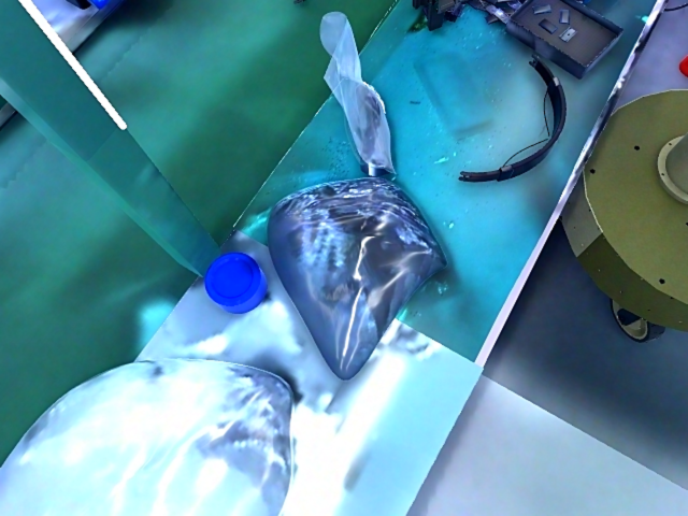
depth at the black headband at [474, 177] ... 709 millimeters
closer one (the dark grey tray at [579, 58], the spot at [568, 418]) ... the dark grey tray at [579, 58]
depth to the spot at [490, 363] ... 1409 millimeters
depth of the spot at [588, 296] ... 1461 millimeters
